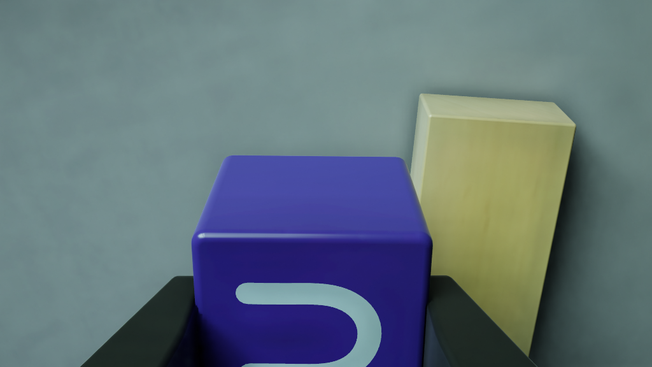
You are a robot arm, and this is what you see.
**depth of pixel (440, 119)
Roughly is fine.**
Around 13 cm

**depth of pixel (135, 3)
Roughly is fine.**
Around 14 cm

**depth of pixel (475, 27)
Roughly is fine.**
Around 14 cm

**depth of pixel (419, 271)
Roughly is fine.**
Around 8 cm

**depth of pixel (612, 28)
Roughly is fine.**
Around 14 cm

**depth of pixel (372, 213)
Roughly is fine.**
Around 9 cm

